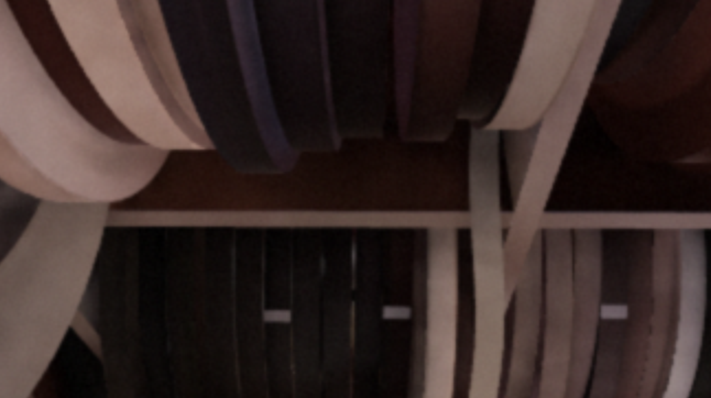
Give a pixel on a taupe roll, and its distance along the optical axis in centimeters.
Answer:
[560, 271], 53.8 centimeters

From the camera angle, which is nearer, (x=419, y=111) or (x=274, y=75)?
(x=274, y=75)

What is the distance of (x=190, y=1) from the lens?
0.647ft

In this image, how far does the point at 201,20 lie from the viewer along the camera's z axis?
203 millimetres

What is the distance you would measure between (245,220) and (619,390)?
0.37 m

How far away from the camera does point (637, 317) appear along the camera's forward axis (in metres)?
0.55

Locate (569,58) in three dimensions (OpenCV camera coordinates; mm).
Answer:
(89, -59, 272)

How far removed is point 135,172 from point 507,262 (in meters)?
0.26

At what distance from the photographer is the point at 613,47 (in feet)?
1.10

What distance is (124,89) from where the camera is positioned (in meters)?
0.26

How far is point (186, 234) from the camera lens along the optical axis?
53.8 centimetres

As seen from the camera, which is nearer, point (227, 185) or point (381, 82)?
point (381, 82)

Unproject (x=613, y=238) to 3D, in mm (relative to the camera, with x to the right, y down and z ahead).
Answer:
(216, 33, 546)

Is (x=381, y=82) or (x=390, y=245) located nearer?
(x=381, y=82)

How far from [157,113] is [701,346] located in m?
0.50

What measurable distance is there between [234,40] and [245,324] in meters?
0.38

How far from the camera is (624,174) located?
1.399ft

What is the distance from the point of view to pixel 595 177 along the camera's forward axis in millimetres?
426
